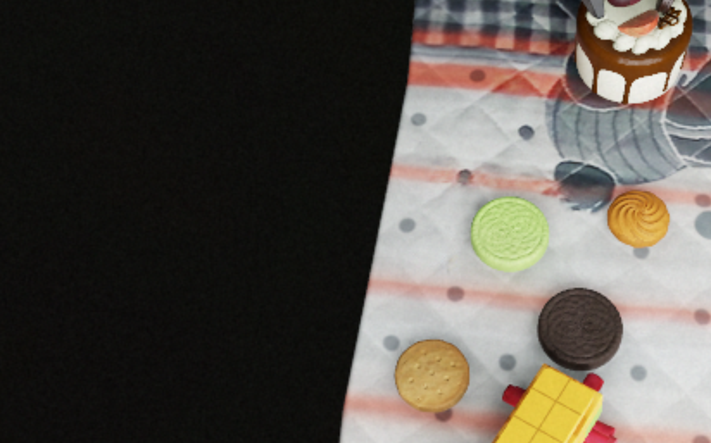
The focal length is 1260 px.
the chocolate drip cake near x=627, y=59 depth estimate	66.5 centimeters.
Distance (the round plain biscuit near x=421, y=386, the dark chocolate cookie near x=592, y=335)	8.9 centimeters.
pixel x=618, y=80 camera distance	68.2 centimeters.
Euclidean the green round disc near x=518, y=243–the chocolate drip cake near x=627, y=59	11.6 centimeters.
